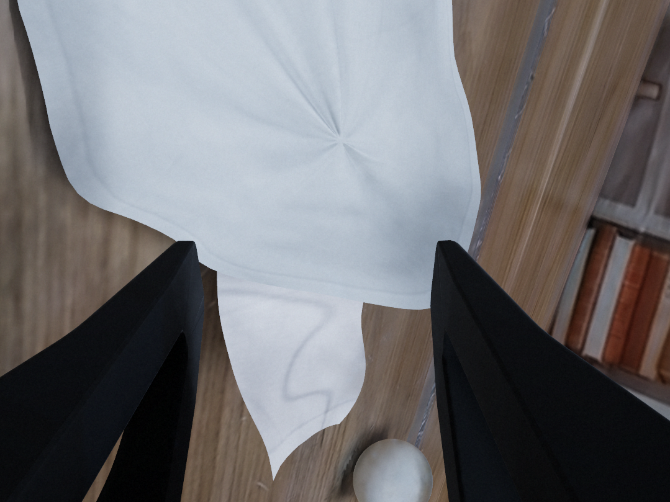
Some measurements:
depth of point (x=345, y=187) 278 millimeters
What's the depth to the white ball seen at (x=395, y=494)? 425 millimeters
Point (x=488, y=239) — depth? 486 millimeters
Camera-to-point (x=526, y=293) range? 620 millimeters
Tell me how far into the scene point (x=287, y=313) sits, measured from the camera. 266 millimeters
From where this photo was taken, how far away is point (x=475, y=278)? 99 millimeters
What's the distance to point (x=241, y=61) from the camera position? 219 millimeters
